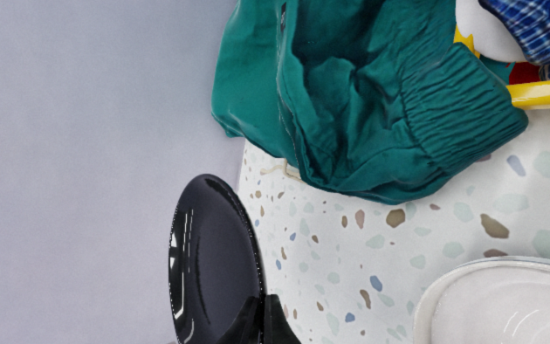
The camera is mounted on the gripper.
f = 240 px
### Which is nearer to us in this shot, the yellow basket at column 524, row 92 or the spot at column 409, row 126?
The yellow basket at column 524, row 92

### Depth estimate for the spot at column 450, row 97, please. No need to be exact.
5 in

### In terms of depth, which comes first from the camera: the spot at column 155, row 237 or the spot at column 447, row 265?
The spot at column 447, row 265

